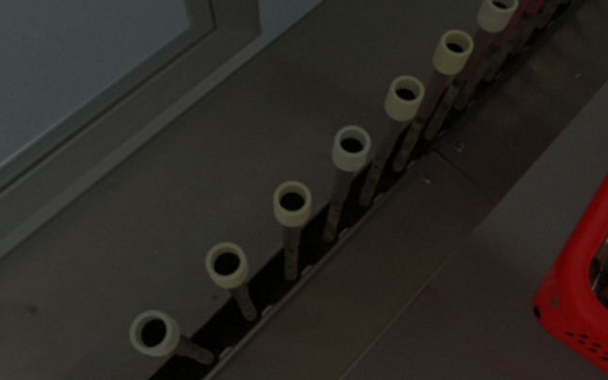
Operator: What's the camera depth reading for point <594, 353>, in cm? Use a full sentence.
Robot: Point <594, 353> sits 55.0 cm from the camera.
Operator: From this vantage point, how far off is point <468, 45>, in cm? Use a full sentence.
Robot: The photo places point <468, 45> at a depth of 32.8 cm.
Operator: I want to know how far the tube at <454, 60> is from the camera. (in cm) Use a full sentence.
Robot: From the look of it, the tube at <454, 60> is 32.6 cm from the camera.
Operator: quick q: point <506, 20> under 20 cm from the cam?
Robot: No
